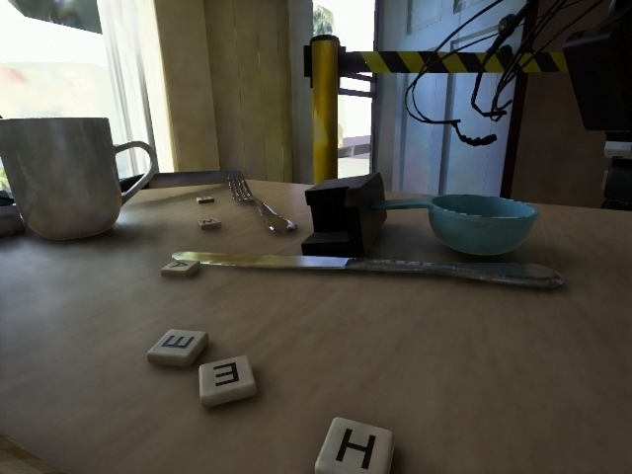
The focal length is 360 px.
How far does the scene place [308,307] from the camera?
186mm

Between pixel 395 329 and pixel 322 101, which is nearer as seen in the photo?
pixel 395 329

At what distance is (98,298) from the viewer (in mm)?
202

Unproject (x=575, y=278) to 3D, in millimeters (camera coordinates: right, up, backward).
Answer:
(151, -25, -209)

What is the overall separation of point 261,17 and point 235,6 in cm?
9.3

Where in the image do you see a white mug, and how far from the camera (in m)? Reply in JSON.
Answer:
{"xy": [71, 184], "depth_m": 0.288}

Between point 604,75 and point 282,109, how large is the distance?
0.967 m

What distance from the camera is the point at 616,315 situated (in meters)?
0.170

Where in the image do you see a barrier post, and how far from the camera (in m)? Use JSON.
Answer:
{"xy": [320, 66], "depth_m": 0.837}

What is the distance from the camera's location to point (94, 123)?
11.60 inches

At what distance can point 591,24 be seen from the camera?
145.4 centimetres

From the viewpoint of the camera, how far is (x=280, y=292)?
7.99 inches

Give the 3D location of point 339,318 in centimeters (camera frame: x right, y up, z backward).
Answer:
(1.1, -4.0, -17.5)

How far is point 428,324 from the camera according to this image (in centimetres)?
16.8

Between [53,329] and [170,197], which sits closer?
[53,329]

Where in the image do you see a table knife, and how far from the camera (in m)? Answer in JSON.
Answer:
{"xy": [537, 274], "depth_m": 0.202}

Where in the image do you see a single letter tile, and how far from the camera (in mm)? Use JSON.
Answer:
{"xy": [175, 266], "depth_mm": 232}

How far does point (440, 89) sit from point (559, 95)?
0.588 meters

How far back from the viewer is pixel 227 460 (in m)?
0.103

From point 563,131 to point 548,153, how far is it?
0.343 ft
